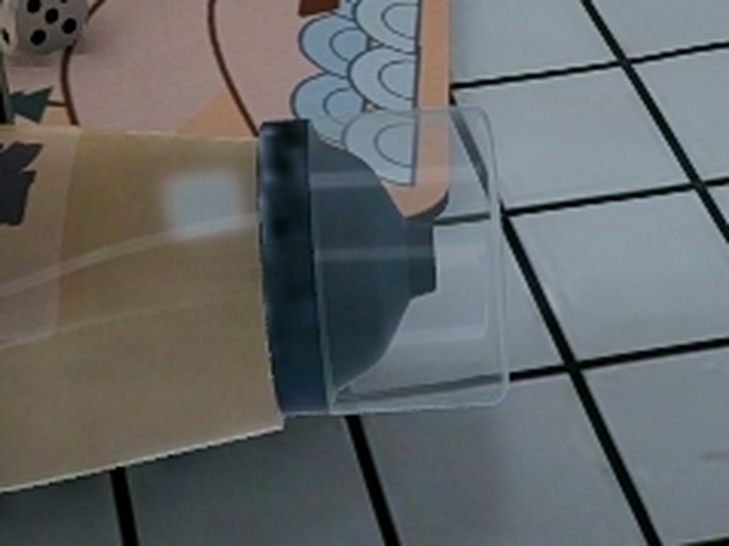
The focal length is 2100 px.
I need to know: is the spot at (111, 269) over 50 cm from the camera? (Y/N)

N.

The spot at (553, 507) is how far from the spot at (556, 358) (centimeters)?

3.7 cm.

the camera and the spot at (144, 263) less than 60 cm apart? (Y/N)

Y.

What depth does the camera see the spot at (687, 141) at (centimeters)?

40.3 cm.

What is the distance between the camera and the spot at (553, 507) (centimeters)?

32.0 cm.

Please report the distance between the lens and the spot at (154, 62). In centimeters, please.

43.0 cm.

